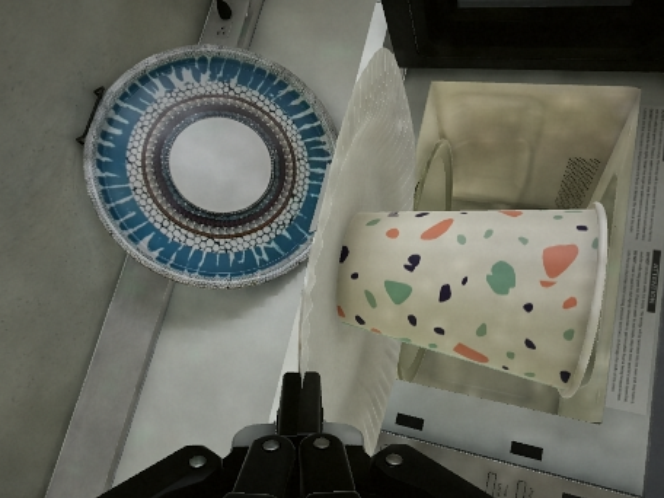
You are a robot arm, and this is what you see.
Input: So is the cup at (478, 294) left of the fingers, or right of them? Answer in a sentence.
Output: To grasp the cup at (478, 294), the jaws have to slide right.
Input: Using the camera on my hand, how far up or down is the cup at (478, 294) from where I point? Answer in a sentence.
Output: The vertical component of the cup at (478, 294)'s offset from the gripper axis, in the wrist image, is 1.8 centimetres up.
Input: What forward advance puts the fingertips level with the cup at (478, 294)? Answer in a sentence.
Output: The axial distance from the jaws to the cup at (478, 294) is 5.0 centimetres.
